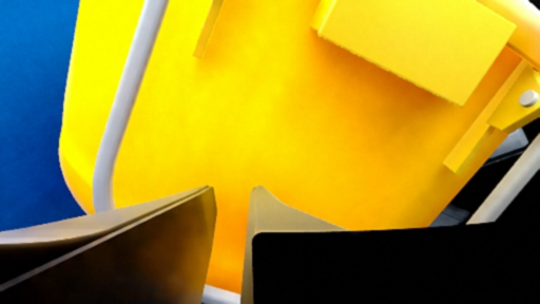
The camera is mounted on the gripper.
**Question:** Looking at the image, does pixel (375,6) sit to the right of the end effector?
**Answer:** yes

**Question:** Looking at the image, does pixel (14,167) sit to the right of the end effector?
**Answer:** no

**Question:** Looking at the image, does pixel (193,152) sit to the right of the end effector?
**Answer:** no

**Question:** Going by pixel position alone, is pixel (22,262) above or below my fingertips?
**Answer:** Pixel (22,262) appears below the fingertips in the picture.

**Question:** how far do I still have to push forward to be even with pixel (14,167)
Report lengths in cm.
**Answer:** I'd say 10.1 cm.

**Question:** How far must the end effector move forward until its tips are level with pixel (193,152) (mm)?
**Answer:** 9 mm ahead.

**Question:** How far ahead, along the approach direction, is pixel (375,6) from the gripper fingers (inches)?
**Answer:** Roughly 0.2 in.

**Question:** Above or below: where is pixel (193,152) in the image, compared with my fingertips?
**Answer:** In the image, pixel (193,152) is above the fingertips.

